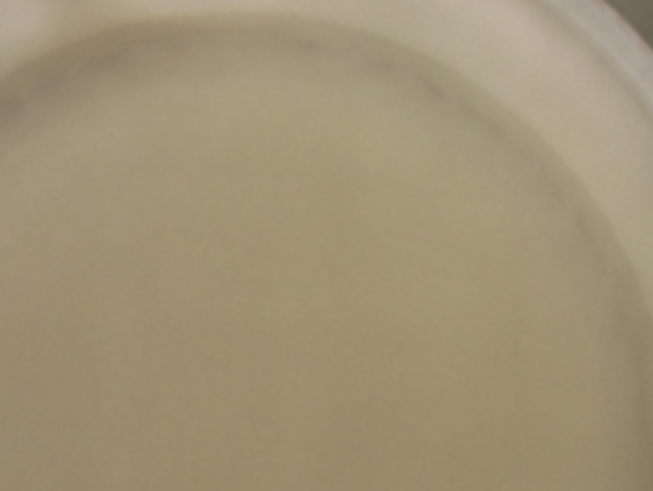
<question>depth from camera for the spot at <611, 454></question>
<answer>5.5 inches or so.</answer>
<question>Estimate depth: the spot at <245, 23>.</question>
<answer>Roughly 5.6 inches.</answer>
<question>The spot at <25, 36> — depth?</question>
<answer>Its depth is about 5.4 inches.</answer>
